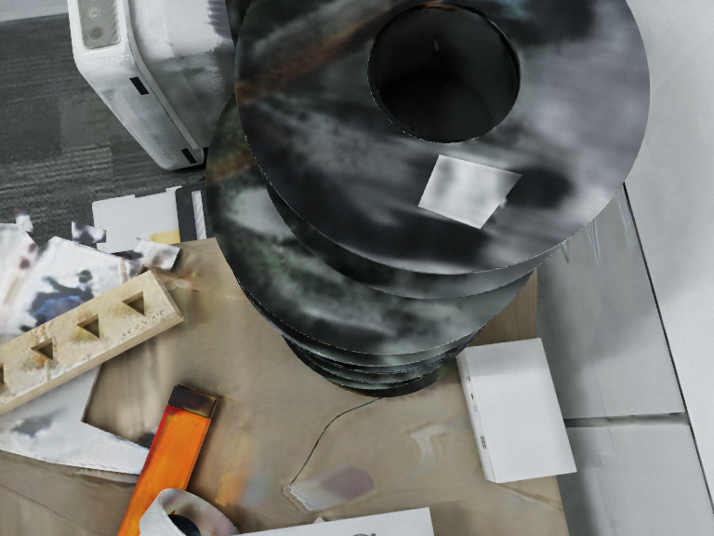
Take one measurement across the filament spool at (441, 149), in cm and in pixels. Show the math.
Physical span ≈ 18.1 cm
Endpoints: (251, 149), (639, 149)
Span in the image = 639 - 251 = 388 px
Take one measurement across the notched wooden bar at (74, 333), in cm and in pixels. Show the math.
Physical span ≈ 6.3 cm
Endpoints: (64, 312), (92, 367)
Span in the image = √((92 - 64)² + (367 - 312)²) = 62 px
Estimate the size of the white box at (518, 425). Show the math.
Physical span ≈ 12.7 cm
Endpoints: (499, 343), (531, 478)
Span in the image = √((531 - 499)² + (478 - 343)²) = 139 px
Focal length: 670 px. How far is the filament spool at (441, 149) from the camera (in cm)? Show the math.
Depth = focal length × physical span / span in the image = 670 × 18.1 / 388 = 31.3 cm
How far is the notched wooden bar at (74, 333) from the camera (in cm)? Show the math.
Depth = focal length × physical span / span in the image = 670 × 6.3 / 62 = 68.1 cm
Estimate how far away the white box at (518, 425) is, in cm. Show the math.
Depth = focal length × physical span / span in the image = 670 × 12.7 / 139 = 61.2 cm
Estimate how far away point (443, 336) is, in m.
0.36
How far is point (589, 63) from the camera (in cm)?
32.3
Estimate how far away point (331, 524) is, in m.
0.58
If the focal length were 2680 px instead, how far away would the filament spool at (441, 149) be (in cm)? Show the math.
Depth = focal length × physical span / span in the image = 2680 × 18.1 / 388 = 125.0 cm
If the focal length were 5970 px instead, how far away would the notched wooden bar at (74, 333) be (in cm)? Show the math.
Depth = focal length × physical span / span in the image = 5970 × 6.3 / 62 = 606.6 cm
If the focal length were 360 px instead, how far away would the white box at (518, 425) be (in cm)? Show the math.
Depth = focal length × physical span / span in the image = 360 × 12.7 / 139 = 32.9 cm
